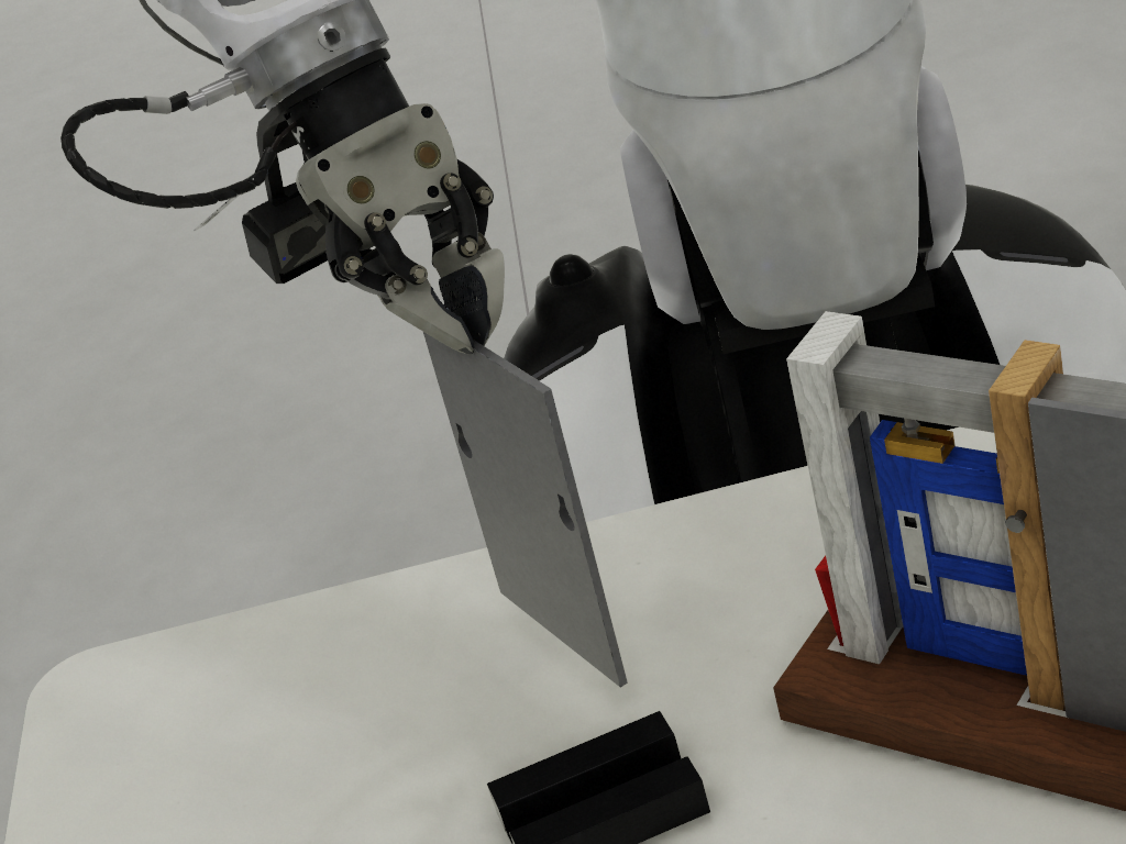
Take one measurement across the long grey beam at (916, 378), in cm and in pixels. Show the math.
Physical size ≈ 3.1 cm
Edge pixels: (910, 418), (921, 354)
Size in the image = √((921 − 910)² + (418 − 354)²) = 65 px
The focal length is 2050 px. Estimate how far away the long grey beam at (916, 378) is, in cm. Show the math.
Distance = focal length × physical size / size in the image = 2050 × 3.1 / 65 = 97.8 cm
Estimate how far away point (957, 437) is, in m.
1.267
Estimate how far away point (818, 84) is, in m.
1.377
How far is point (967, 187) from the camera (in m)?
2.045
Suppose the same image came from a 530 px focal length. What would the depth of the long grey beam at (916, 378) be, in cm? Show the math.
Distance = focal length × physical size / size in the image = 530 × 3.1 / 65 = 25.3 cm
